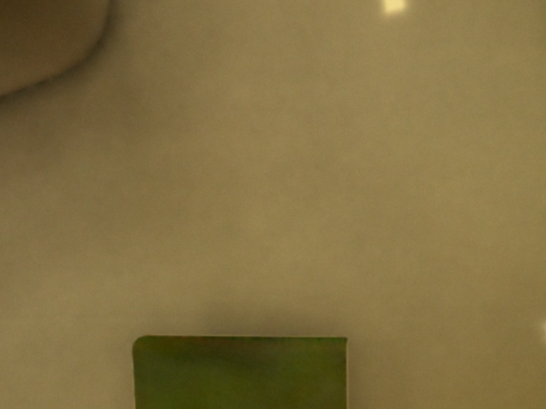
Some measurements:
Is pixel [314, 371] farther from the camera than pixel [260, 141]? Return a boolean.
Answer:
false
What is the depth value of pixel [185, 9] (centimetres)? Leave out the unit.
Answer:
11.5
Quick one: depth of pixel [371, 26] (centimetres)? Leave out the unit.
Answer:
11.8
